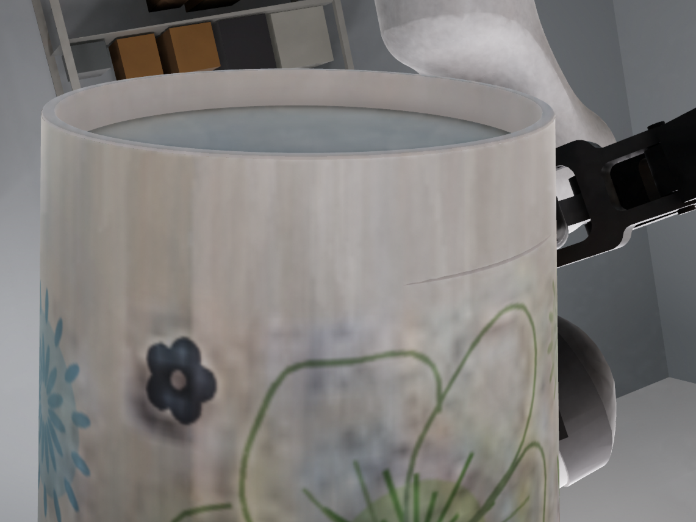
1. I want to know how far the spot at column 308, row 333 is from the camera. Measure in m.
0.071 meters
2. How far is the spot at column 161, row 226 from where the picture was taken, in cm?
7.1 centimeters
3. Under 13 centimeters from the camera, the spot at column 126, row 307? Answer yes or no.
Yes
